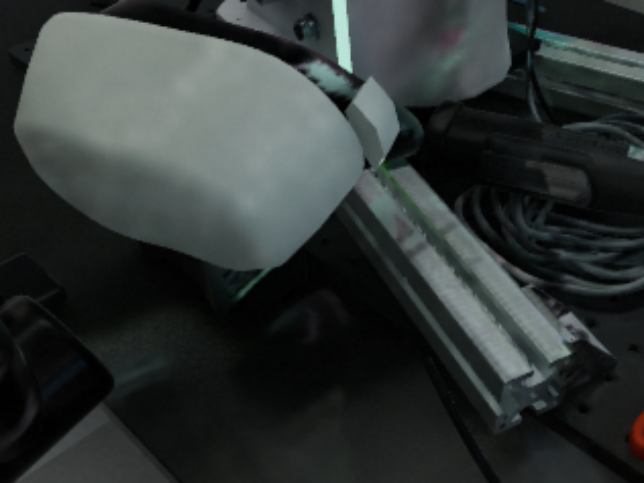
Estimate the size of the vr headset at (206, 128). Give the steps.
Physical span: about 15.4 cm
Endpoints: (55, 14), (326, 220)
Span in pixels = sqrt((326 - 55)^2 + (220 - 14)^2) = 340 px
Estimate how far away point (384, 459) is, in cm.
33.9
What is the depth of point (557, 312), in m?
0.378
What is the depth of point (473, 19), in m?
0.438
